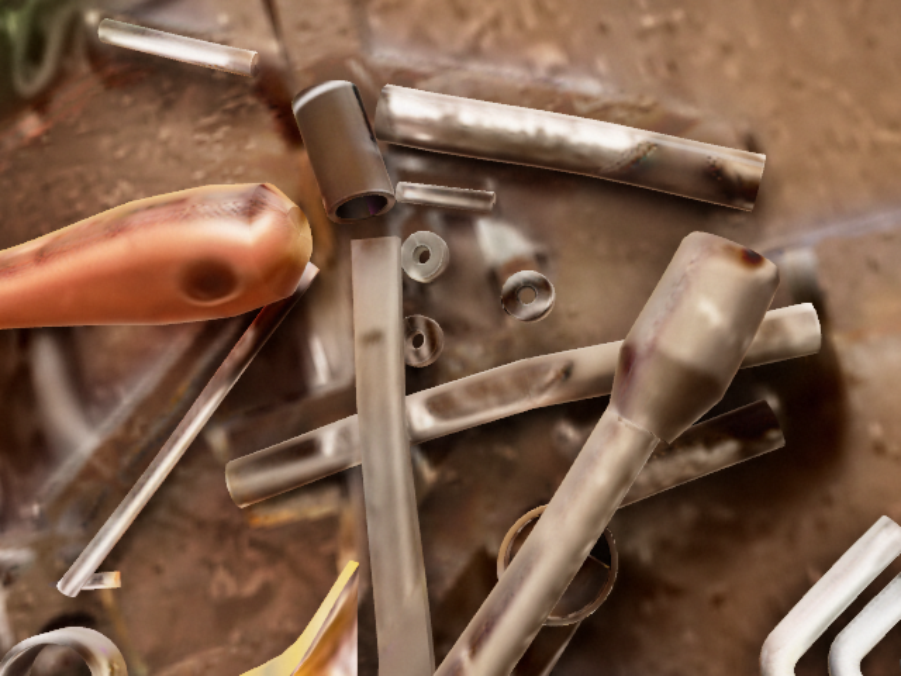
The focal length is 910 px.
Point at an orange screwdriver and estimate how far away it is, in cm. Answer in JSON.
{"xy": [248, 231], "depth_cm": 19.5}
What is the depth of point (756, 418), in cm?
20.0
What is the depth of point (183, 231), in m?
0.196
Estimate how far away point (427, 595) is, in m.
0.205
